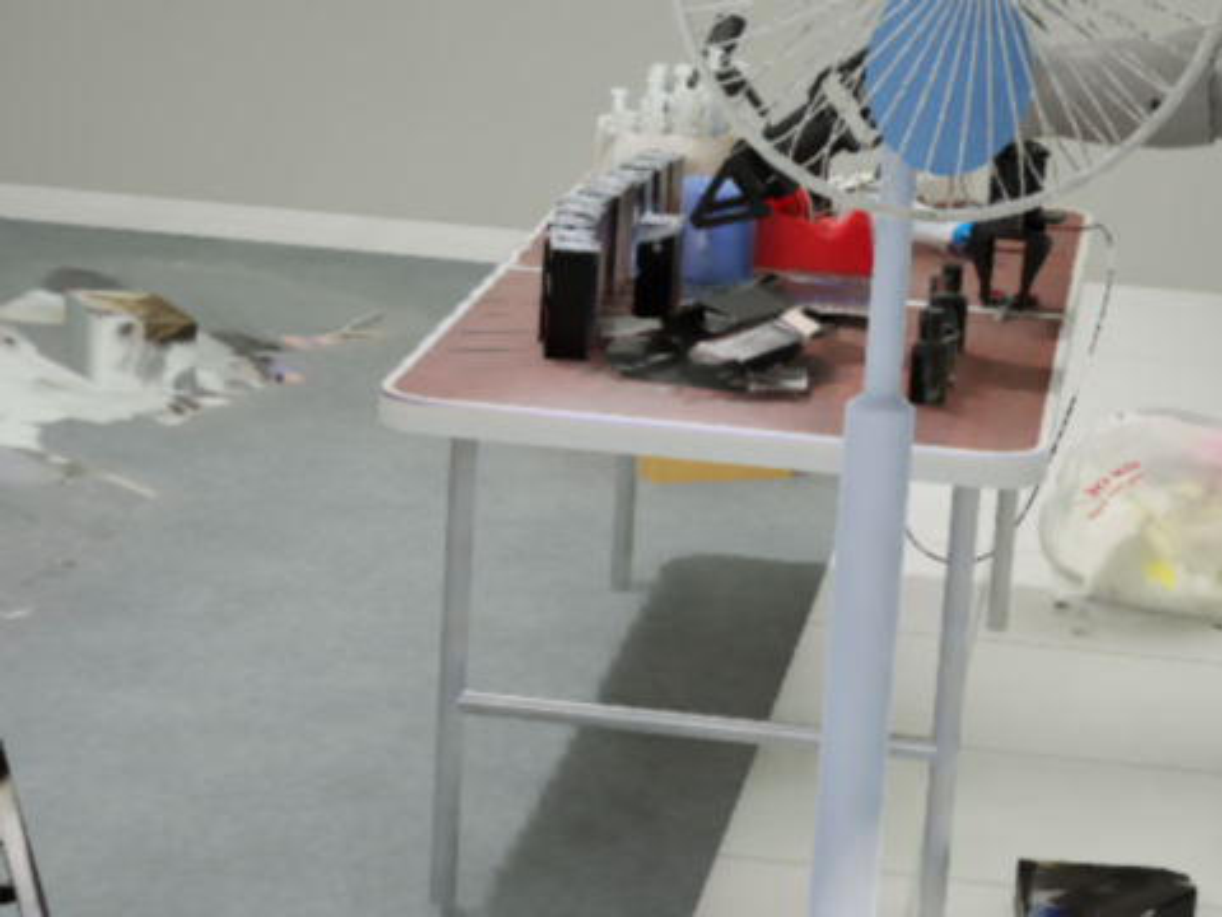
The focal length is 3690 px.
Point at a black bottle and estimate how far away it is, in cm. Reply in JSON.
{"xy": [933, 370], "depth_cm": 333.5}
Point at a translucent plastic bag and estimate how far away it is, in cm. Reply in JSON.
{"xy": [1126, 518], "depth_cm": 451.4}
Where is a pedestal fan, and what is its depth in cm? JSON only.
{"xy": [927, 98], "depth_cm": 265.6}
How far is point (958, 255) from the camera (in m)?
4.007
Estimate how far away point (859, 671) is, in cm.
284.8
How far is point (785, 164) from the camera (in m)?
2.634
